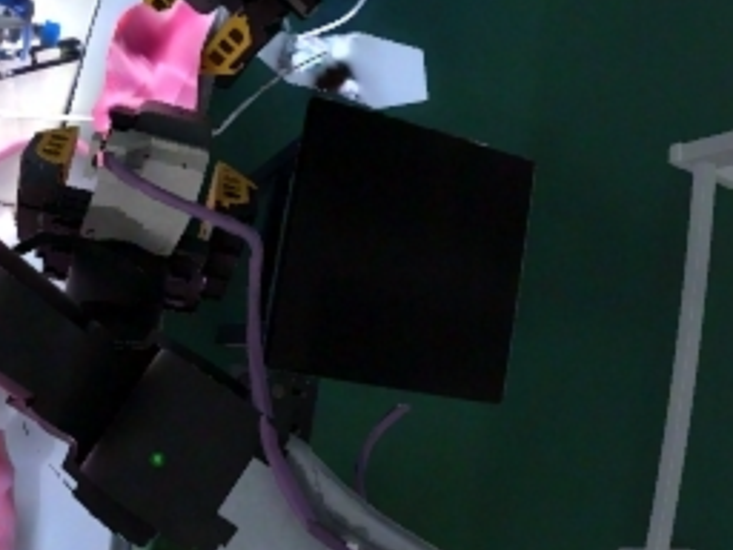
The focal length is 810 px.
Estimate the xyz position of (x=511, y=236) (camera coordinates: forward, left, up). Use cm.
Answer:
(116.5, -20.9, 5.7)

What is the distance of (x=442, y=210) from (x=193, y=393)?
2.706 ft

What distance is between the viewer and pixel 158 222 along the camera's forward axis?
1.364ft

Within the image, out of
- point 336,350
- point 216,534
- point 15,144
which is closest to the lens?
point 216,534

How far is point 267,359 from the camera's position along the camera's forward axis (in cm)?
102.1

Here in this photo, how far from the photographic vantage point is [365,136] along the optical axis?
1.09 meters

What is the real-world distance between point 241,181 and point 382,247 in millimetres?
592

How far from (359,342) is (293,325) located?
0.306ft

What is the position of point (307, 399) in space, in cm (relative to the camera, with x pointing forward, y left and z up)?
(70.2, 5.2, -10.8)

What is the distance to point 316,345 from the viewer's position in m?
1.04

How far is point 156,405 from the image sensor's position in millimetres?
332

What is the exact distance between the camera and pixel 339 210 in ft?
3.51

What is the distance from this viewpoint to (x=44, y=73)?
654 millimetres

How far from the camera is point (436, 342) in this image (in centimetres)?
110.9

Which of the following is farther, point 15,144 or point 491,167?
point 491,167

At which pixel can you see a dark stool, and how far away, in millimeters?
(379, 236), 1087 millimeters

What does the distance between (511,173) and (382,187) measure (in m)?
0.21

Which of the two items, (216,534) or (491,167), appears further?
(491,167)
